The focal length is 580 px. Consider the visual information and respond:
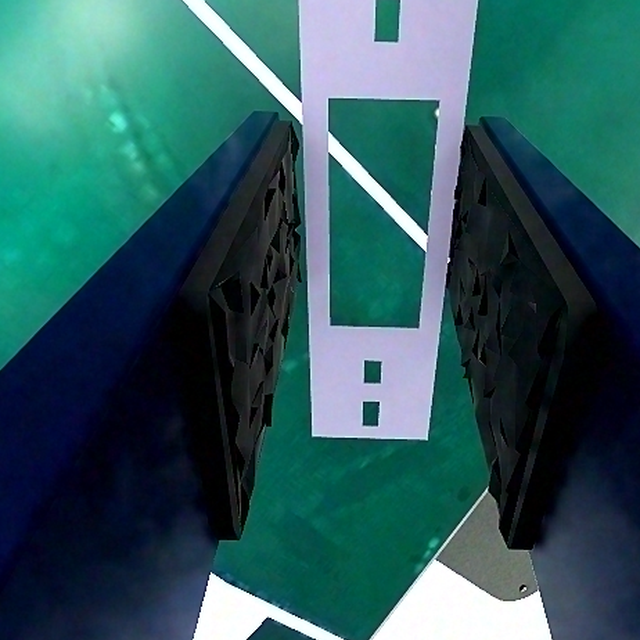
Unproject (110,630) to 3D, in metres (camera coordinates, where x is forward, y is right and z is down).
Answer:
(0.030, -0.011, 0.016)

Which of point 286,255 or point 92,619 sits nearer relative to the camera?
point 92,619

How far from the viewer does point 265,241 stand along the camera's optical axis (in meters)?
0.059

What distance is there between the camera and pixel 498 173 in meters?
0.061

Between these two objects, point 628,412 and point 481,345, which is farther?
point 481,345

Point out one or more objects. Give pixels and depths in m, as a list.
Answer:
- flat rectangular faceplate (330, 45): 0.073 m

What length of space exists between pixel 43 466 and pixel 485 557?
826mm

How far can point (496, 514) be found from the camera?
74.4 centimetres

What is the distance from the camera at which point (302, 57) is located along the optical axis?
0.244ft

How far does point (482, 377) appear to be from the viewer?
0.062 metres

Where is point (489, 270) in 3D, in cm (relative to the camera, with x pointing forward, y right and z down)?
(6.0, 1.8, -0.5)

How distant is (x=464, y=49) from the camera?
7.2 cm

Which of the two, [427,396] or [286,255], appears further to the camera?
[427,396]

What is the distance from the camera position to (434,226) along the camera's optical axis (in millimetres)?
85

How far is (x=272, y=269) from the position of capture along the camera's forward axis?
66 mm

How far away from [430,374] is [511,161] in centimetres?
4.5

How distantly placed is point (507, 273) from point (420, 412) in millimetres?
55

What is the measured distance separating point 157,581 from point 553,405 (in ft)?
0.095
